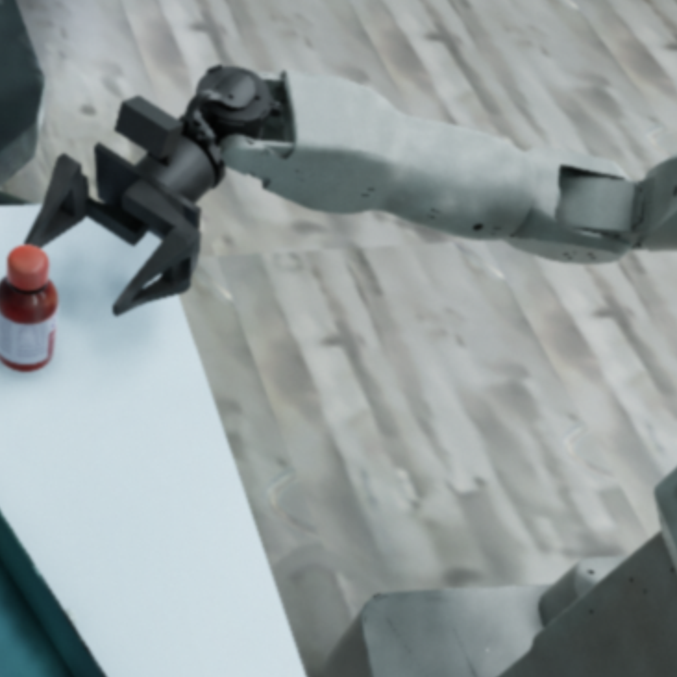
Given the small red bottle at <21, 335> and the spot at <337, 132>, return the one farther from the camera. -> spot at <337, 132>
What depth would a depth sensor at the camera report for the spot at <398, 135>? Give it in millimeters. Leave out the unit. -> 893
Tell me if the spot at <528, 618> is nearer to the camera than 3000 mm. Reply YES or NO. -> YES
Compute the depth of the spot at <633, 644> in camera coordinates. Give it in millimeters. Leave out the unit. -> 879
Distance, the spot at <337, 132> to the small red bottle at <21, 335>? Give it in millimeters. Leave out the unit. -> 331
